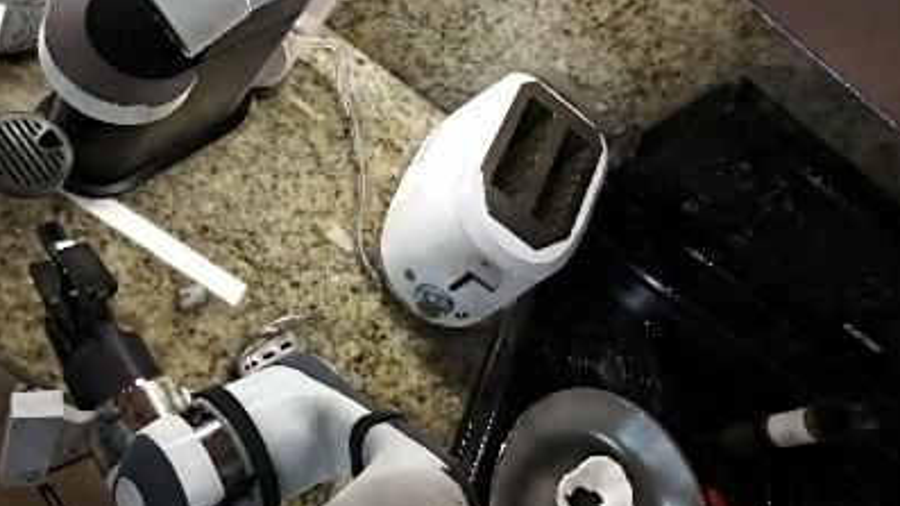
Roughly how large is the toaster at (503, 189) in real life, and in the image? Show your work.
Actual span ≈ 31.2 cm
Edges: (411, 312), (567, 104)
Span in pixels = √((567 − 411)² + (312 − 104)²) = 260 px
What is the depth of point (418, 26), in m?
1.110
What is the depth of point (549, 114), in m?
1.032
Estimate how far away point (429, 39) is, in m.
1.120
